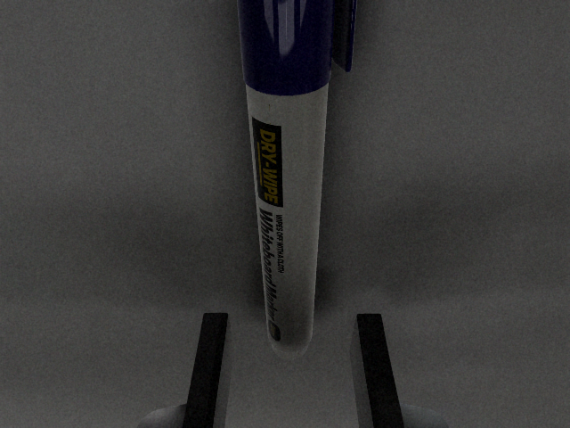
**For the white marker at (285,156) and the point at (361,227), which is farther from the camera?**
the point at (361,227)

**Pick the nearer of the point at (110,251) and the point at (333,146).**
the point at (333,146)

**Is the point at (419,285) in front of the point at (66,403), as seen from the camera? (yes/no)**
yes

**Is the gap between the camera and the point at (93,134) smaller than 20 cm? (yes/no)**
yes

